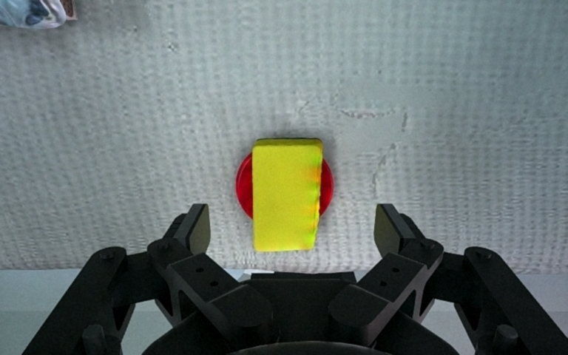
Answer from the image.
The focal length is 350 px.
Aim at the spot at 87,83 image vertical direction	up
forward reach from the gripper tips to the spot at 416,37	6.6 inches
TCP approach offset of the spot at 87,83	6.5 inches
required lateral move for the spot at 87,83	left
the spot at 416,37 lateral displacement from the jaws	4.5 inches to the right
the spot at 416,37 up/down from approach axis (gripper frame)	3.6 inches up
